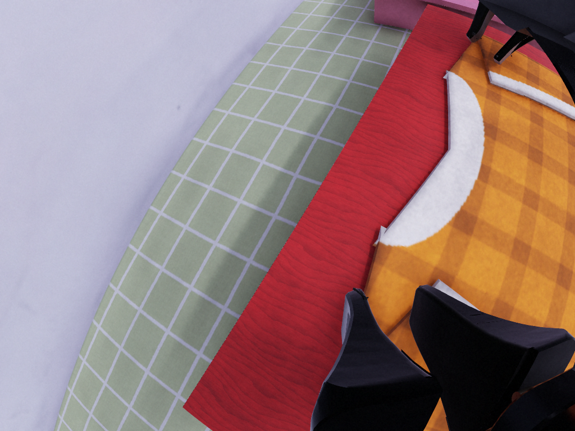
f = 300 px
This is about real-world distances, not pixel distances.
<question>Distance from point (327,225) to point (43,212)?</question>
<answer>22.5 centimeters</answer>
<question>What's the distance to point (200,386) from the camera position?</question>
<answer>14.5 centimeters</answer>
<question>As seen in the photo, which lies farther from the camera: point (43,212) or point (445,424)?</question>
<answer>Point (43,212)</answer>
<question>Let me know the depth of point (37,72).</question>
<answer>14.1 centimeters</answer>
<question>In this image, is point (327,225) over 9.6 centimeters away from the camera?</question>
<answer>Yep</answer>
